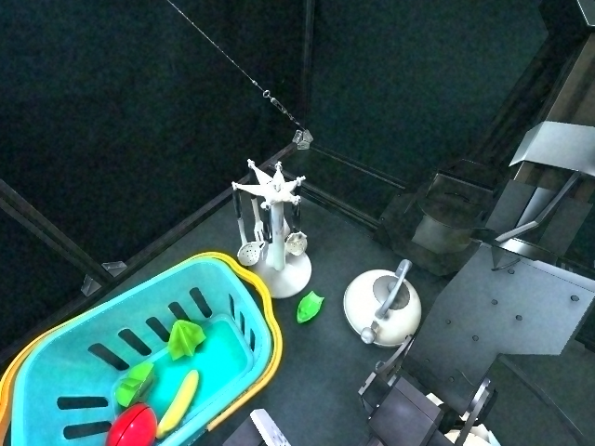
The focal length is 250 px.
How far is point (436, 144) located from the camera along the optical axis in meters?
0.61

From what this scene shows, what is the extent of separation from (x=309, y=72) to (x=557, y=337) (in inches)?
25.81

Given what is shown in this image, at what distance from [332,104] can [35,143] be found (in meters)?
0.57

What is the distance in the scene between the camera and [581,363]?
0.40 metres

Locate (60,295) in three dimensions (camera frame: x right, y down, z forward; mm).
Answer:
(-385, 117, 409)

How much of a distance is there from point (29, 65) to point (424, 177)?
2.307 ft

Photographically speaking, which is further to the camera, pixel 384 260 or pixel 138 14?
pixel 384 260

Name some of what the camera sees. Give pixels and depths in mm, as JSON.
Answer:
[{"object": "red toy food", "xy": [130, 412], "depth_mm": 303}, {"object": "cream kettle", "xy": [391, 332], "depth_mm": 375}, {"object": "perforated toy utensil", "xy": [298, 242], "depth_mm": 401}, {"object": "kitchen utensil", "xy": [266, 246], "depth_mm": 380}]

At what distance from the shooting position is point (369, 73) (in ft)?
1.79

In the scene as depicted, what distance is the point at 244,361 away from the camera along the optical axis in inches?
15.13

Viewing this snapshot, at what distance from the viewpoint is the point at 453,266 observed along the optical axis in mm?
461

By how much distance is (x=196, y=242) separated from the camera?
1.728 feet

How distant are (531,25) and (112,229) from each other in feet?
2.64

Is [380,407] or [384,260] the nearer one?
[380,407]

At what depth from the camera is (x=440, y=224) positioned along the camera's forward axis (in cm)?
43.5

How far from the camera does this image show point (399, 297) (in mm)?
376

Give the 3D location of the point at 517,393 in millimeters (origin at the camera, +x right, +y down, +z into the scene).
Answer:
(323, 251, 369)

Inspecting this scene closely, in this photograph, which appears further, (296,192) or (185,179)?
(185,179)
